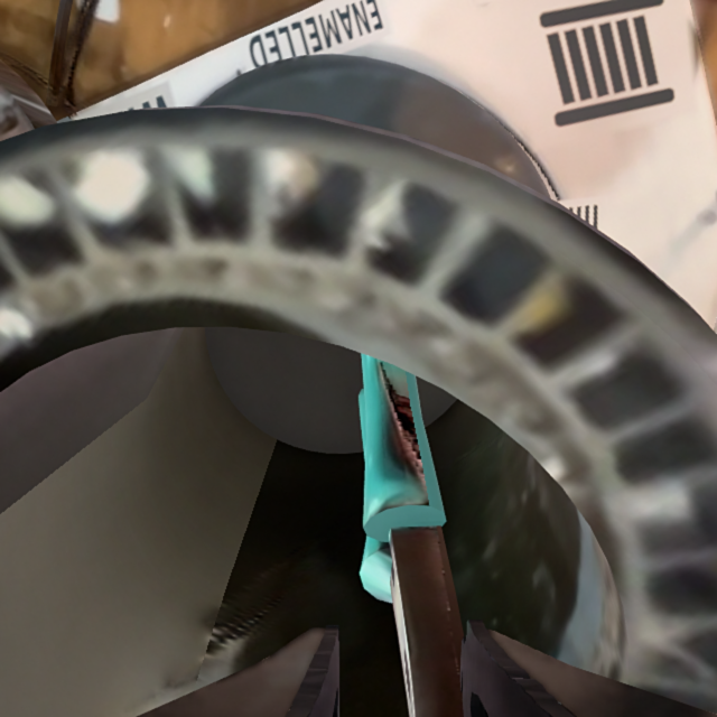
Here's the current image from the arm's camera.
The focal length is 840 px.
Input: dist the spot at pixel x=352, y=532 to the spot at pixel x=539, y=166? (Unit: cm) Roughly is fine.
Output: about 13 cm
Input: Tell me the distance from the camera to the spot at pixel x=539, y=166. (Unit: cm) Roughly is fine.
Output: about 27 cm
Input: Which is nearest the camera out of the spot at pixel x=372, y=232 and the spot at pixel x=635, y=241?
Output: the spot at pixel x=372, y=232
Input: Measure how far the spot at pixel x=635, y=241 and the spot at pixel x=494, y=214 are from each other. (Unit: cm) Roughly is fine.
Output: about 19 cm
Input: How far does the spot at pixel x=645, y=216 lie from the point of view of this shot? (Unit: cm) Roughly is fine.
Output: about 27 cm
Input: How much extra depth does the spot at pixel x=601, y=208 have over the spot at pixel x=494, y=214? (Unit: cm) Roughly is fine.
Output: about 17 cm
